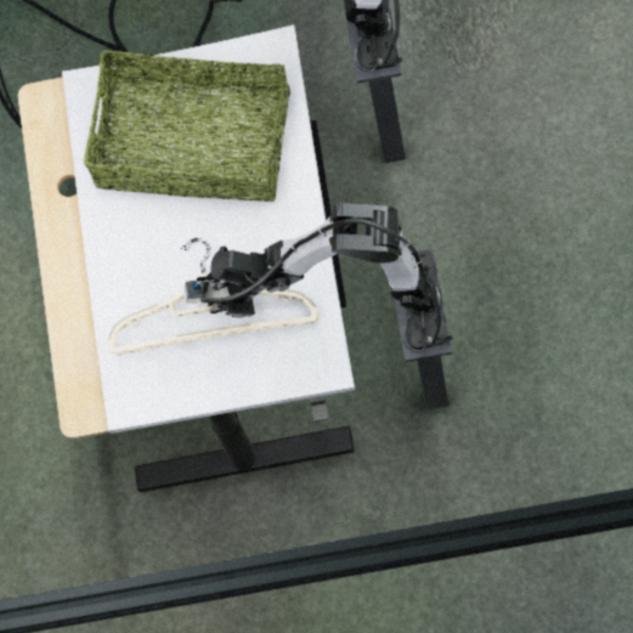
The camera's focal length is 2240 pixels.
> How far do you reckon the beige clothes hanger near column 312, row 306 is from the green woven basket near column 141, row 181? (Unit: m) Answer in JSON.
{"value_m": 0.46}
> depth from camera for pixel column 557, row 170
(Unit: m) Answer in JSON.
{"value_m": 5.28}
> From where this photo was taken, how far away is pixel column 554, row 379? (Unit: m) Answer in JSON.
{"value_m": 5.12}
> What's the distance from my viewpoint to the green woven basket near column 141, row 181? (Unit: m) Answer in JSON.
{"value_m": 4.65}
> distance from camera to the beige clothes hanger near column 312, row 306? (Unit: m) Answer in JSON.
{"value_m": 4.50}
> So how far away from us is pixel column 349, row 312 in this picture? (Unit: m) Answer in JSON.
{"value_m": 5.21}
> Give me the range from the camera to pixel column 380, row 41. (Unit: m) Answer in JSON.
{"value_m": 4.69}
> What is the depth value of pixel column 289, row 563? (Unit: m) Answer in JSON.
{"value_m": 2.89}
